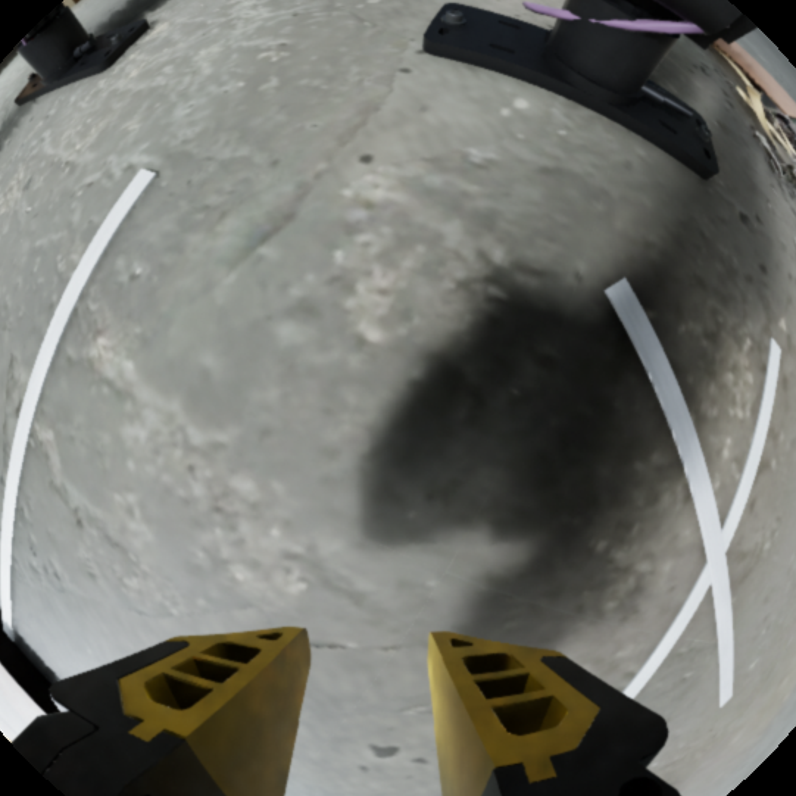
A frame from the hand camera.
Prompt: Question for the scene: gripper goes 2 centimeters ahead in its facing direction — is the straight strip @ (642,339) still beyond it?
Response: yes

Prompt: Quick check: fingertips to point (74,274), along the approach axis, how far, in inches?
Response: The forward distance from the fingertips along the gripper's axis to point (74,274) is 1.8 inches.

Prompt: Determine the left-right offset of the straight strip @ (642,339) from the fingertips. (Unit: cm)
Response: The side-to-side move that centers the gripper on the straight strip @ (642,339) is 11.0 centimeters to the right.

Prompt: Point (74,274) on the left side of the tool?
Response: yes

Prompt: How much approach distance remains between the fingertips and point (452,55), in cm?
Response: The approach-axis offset between the TCP and point (452,55) is 6.2 centimeters.

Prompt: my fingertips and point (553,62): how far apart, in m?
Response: The gap between the jaw tips and point (553,62) is about 0.274 meters.

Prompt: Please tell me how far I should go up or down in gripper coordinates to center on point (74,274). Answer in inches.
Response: In the tool frame, the vertical correction needed to align with point (74,274) is 5.1 inches up.

